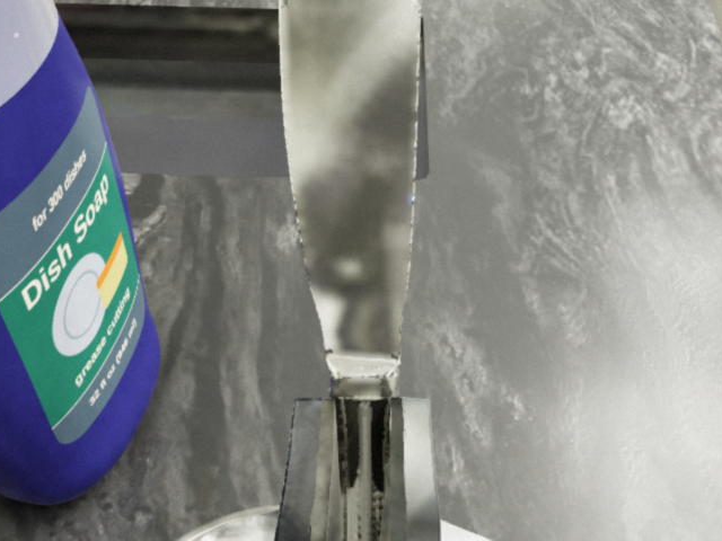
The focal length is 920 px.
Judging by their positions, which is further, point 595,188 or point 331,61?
point 595,188

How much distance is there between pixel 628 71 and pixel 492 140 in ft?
0.341

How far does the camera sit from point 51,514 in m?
0.343

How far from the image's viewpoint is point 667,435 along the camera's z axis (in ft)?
1.204

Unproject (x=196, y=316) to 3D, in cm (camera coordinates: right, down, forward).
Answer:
(-7.2, 2.0, 40.5)

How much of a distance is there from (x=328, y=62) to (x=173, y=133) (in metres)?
0.672

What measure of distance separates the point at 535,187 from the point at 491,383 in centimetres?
12.3

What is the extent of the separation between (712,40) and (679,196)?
0.143 m

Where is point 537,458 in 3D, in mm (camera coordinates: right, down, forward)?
(69, 74, 360)

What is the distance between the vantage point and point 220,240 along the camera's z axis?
0.435 metres

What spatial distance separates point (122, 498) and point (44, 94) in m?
0.168

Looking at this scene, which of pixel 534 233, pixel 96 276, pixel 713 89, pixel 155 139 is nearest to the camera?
pixel 96 276

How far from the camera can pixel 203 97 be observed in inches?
29.64

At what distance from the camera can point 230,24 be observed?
570 millimetres

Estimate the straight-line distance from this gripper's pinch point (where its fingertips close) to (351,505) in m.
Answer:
0.013

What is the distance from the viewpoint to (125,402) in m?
0.345

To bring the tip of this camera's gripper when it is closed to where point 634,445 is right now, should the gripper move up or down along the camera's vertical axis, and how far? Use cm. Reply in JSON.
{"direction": "down", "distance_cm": 3.9}

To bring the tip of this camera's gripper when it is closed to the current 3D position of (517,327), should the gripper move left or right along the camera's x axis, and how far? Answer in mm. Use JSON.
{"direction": "right", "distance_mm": 68}

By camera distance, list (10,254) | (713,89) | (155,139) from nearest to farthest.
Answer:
1. (10,254)
2. (713,89)
3. (155,139)

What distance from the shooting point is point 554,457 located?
0.360m

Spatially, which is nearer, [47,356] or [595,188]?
[47,356]

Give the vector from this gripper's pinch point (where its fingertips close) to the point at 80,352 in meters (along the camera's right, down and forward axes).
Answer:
(-0.093, -0.004, 0.143)

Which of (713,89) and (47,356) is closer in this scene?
(47,356)

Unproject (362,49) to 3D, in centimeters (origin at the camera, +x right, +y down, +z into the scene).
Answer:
(0.0, -3.1, 13.1)

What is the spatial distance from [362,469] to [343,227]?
46 millimetres

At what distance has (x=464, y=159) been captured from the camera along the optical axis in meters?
0.474

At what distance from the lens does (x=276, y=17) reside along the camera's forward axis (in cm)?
56.5
